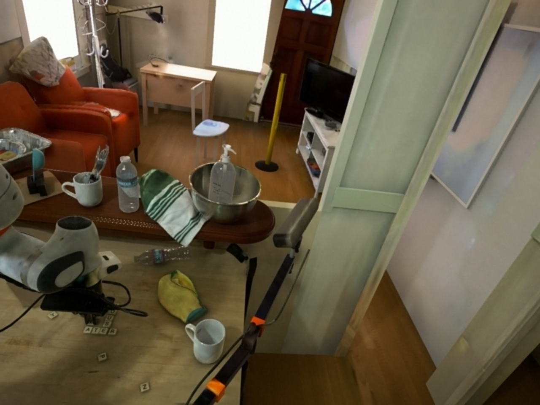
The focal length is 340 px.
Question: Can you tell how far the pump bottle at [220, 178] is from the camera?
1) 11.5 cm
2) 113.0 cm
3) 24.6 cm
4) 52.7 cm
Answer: 2

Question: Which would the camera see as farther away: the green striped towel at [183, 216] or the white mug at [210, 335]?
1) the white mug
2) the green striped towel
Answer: 2

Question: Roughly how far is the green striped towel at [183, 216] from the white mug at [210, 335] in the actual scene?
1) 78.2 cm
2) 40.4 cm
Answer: 2

